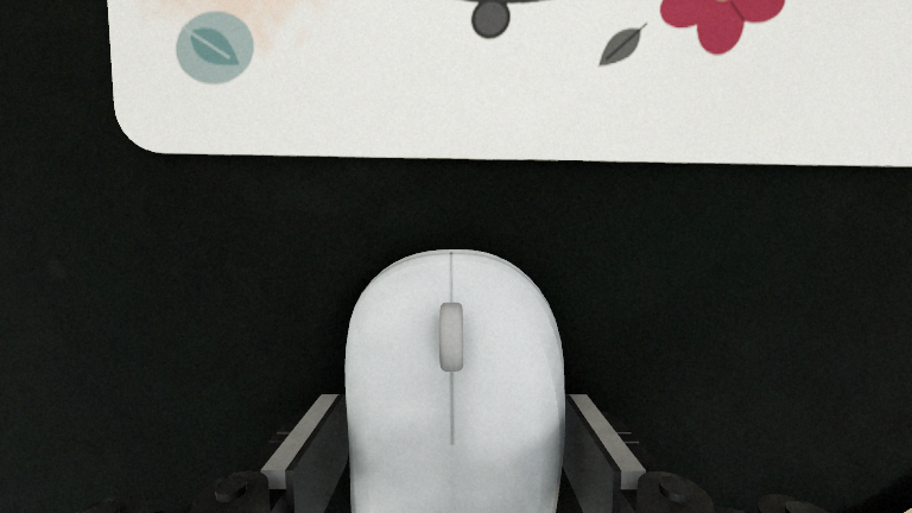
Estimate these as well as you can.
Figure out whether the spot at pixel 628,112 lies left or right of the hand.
Right.
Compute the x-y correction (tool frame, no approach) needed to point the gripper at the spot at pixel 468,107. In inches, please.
0.2 inches to the right, then 3.8 inches up.
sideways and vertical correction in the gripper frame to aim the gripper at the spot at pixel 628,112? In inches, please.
2.1 inches to the right, then 3.7 inches up.
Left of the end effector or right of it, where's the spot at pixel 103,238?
Left.
